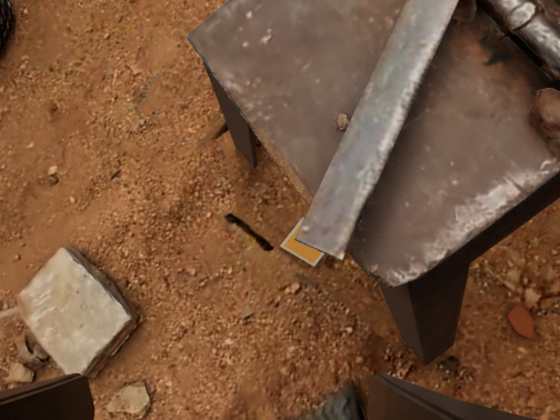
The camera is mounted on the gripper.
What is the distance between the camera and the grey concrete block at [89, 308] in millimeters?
684 mm
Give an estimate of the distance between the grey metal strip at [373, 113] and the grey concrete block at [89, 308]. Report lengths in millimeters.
527 mm
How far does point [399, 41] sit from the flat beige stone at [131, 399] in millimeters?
563 mm
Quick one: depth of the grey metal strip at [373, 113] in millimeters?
238 mm
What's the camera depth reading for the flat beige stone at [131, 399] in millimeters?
690 mm
